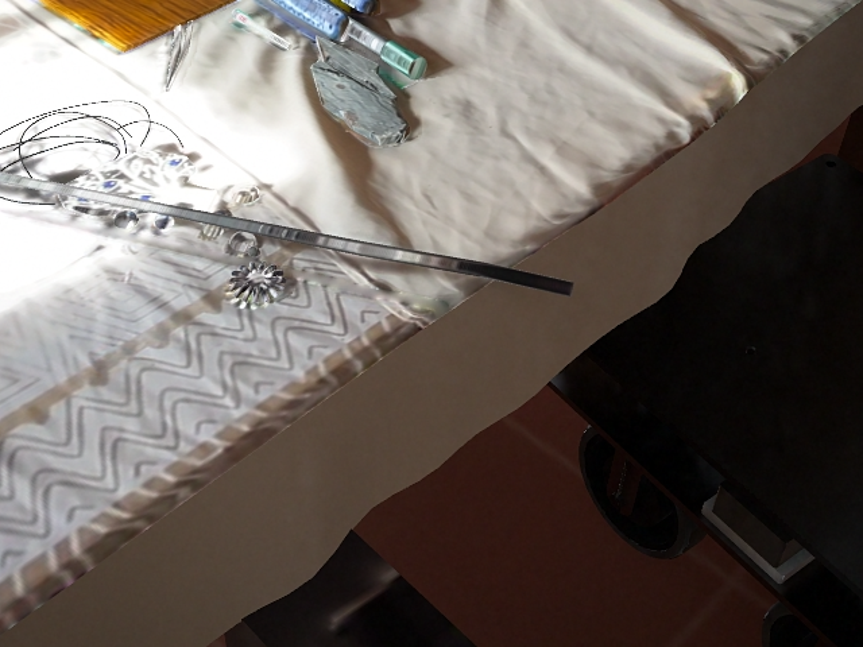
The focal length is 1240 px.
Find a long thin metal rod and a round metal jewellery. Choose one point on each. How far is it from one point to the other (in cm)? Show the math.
Long thin metal rod: pixel (58, 189), depth ≈ 78.0 cm
Round metal jewellery: pixel (242, 282), depth ≈ 74.2 cm
Gap in the image plane ≈ 13.5 cm
Depth gap = 78.0 - 74.2 = 3.8 cm
Total distance = sqrt(gap in the image plane^2 + depth gap^2) = sqrt(13.5^2 + 3.8^2) = 14.0 cm
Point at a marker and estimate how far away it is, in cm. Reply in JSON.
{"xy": [362, 37], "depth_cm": 92.1}
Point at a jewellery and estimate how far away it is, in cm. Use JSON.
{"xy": [171, 181], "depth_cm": 80.9}
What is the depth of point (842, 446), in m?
1.193
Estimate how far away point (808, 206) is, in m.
1.444
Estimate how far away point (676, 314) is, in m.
1.312
